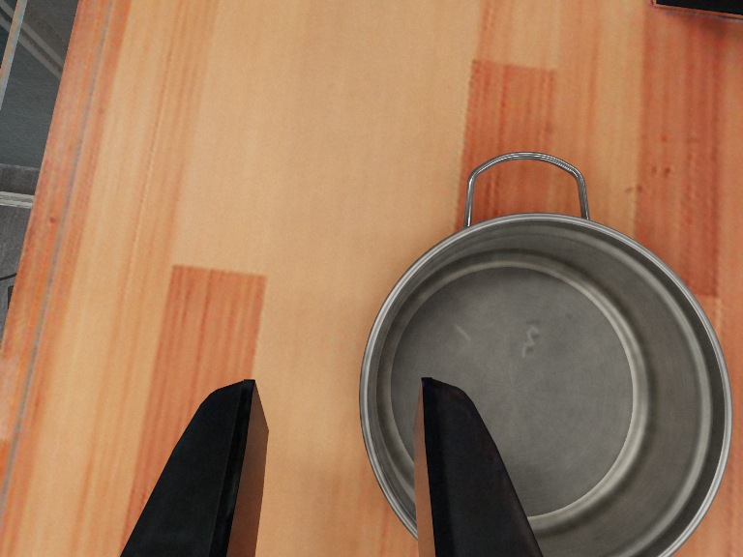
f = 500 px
Am I to the right of the spot at <735, 103>, meaning I should slide left? Format: JSON Answer: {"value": false}
Sideways distance, fingertips to the spot at <516, 279> in centimetres? Format: JSON Positive means right. Answer: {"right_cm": 5.5}
How far does the spot at <728, 121> sit from the gripper fingertips in centimetres? Format: JSON Answer: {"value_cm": 17.2}
How much farther forward along the gripper's axis is the spot at <735, 103> than the fingertips in centimetres? Format: JSON Answer: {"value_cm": 11.2}
